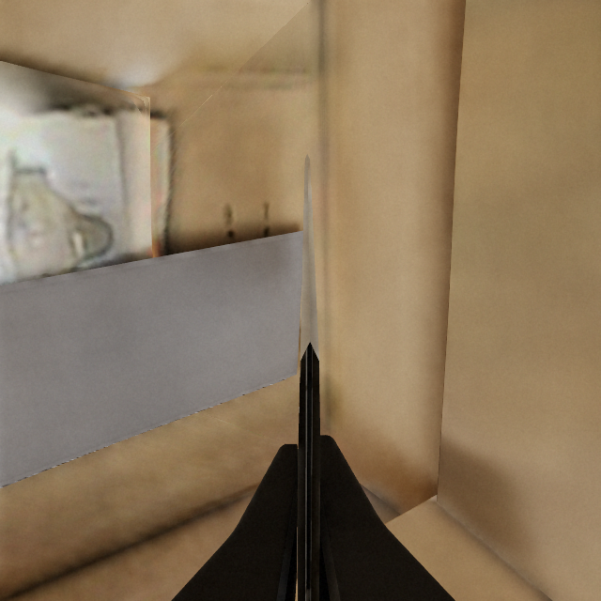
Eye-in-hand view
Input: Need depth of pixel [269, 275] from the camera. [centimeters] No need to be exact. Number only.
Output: 31
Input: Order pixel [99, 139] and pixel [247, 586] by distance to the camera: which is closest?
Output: pixel [247, 586]
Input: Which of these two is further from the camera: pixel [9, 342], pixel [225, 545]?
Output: pixel [9, 342]
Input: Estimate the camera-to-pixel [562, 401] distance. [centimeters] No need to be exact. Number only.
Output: 22
